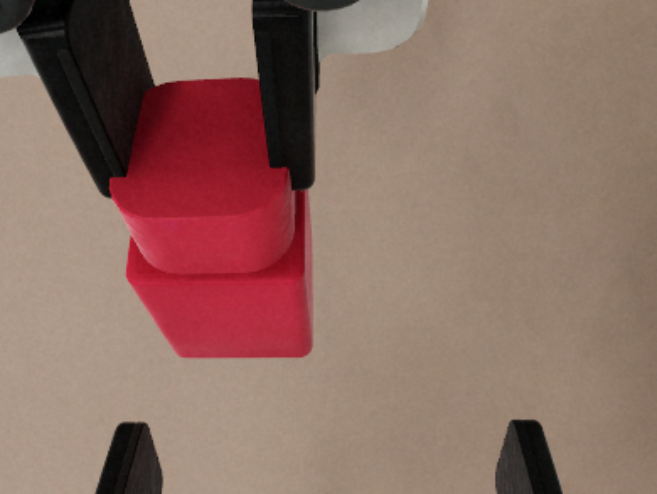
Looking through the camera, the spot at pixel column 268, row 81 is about 2.8 in away.
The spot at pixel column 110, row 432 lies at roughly 10.6 in from the camera.
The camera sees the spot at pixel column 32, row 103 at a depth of 9.8 in.
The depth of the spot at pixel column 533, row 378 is 10.6 in.
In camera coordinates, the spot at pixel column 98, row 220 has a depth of 10.1 in.
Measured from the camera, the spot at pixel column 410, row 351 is 10.5 in away.
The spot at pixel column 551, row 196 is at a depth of 10.2 in.
